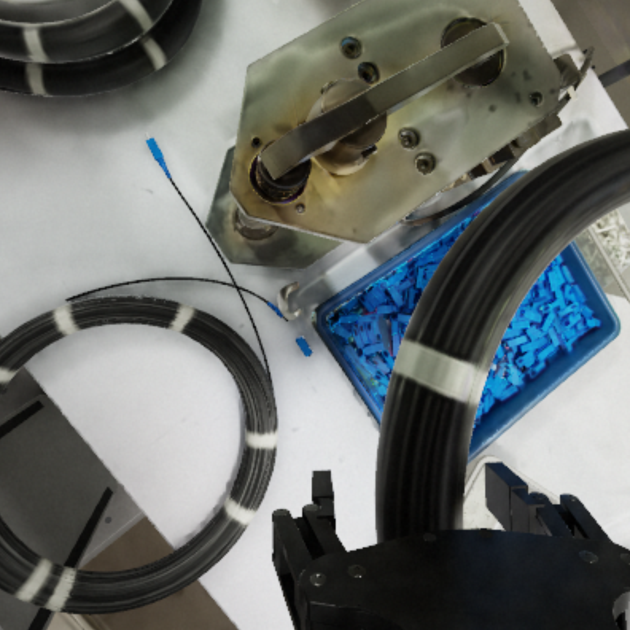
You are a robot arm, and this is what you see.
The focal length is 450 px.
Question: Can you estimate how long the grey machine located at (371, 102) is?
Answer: Approximately 33.4 cm.

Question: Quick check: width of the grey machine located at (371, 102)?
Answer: Approximately 13.5 cm.

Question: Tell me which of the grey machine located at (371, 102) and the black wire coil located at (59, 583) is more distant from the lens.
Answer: The black wire coil.

